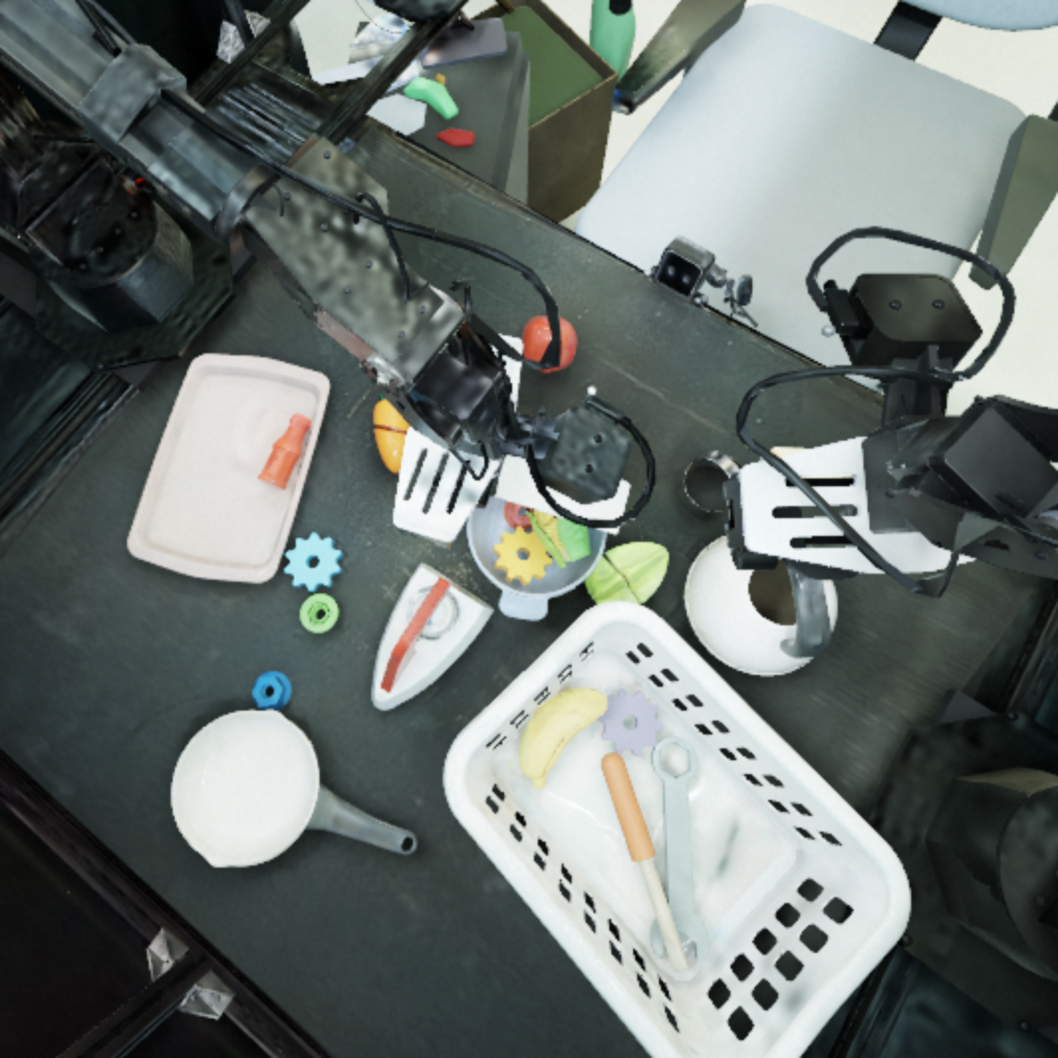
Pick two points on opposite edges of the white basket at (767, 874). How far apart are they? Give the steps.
True size: about 19.9 cm
Edge pixels: (569, 958), (785, 742)
Size in pixels = sqrt((785 - 569)^2 + (958 - 742)^2) = 305 px
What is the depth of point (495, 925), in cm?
54.0
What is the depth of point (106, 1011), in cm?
45.4
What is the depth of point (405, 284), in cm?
32.1
